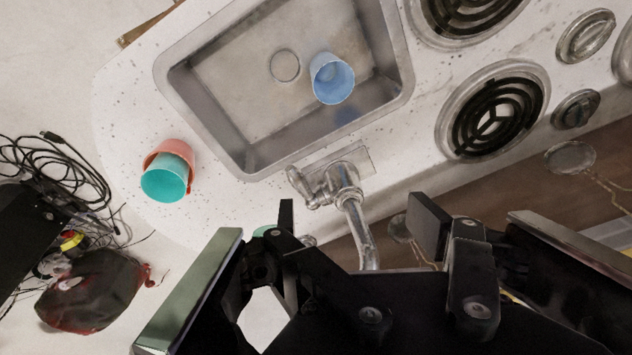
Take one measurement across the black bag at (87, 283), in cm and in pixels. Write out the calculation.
True size ≈ 28.7 cm
Opposite edges: (69, 261), (116, 319)
Apparent size = √((116 - 69)² + (319 - 261)²) = 75 px
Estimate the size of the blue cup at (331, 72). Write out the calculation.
True size ≈ 6.4 cm
Opposite edges: (328, 52), (337, 103)
Apparent size = √((337 - 328)² + (103 - 52)²) = 52 px
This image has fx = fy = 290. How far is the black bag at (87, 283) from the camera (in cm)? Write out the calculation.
Depth = focal length · true size / apparent size = 290 · 28.7 / 75 = 111.0 cm
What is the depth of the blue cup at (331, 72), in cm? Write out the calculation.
Depth = focal length · true size / apparent size = 290 · 6.4 / 52 = 35.7 cm
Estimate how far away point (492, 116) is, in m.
0.355
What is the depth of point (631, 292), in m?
0.079
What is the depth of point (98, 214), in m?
1.137
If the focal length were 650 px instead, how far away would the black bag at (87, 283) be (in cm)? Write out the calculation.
Depth = focal length · true size / apparent size = 650 · 28.7 / 75 = 248.7 cm
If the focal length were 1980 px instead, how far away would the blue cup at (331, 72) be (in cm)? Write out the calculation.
Depth = focal length · true size / apparent size = 1980 · 6.4 / 52 = 243.7 cm
